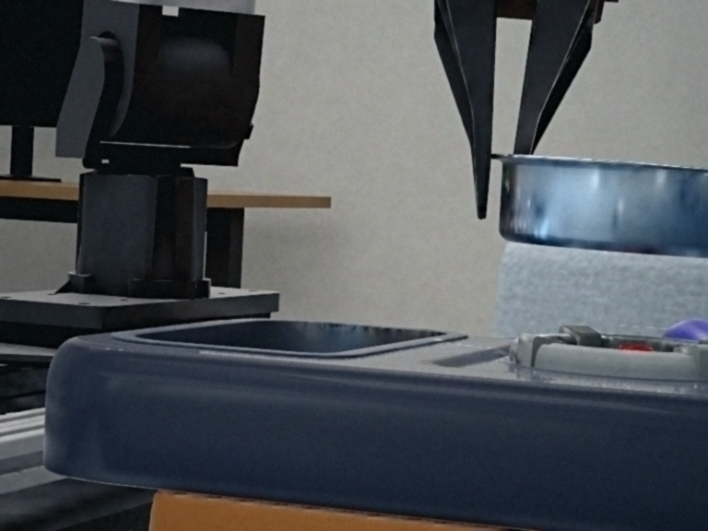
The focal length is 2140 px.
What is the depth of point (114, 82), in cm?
99.0
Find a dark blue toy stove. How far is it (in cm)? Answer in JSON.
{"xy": [410, 414], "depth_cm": 63.7}
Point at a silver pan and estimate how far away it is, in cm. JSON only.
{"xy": [634, 222], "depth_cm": 71.4}
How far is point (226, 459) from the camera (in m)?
0.66
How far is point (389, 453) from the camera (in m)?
0.64
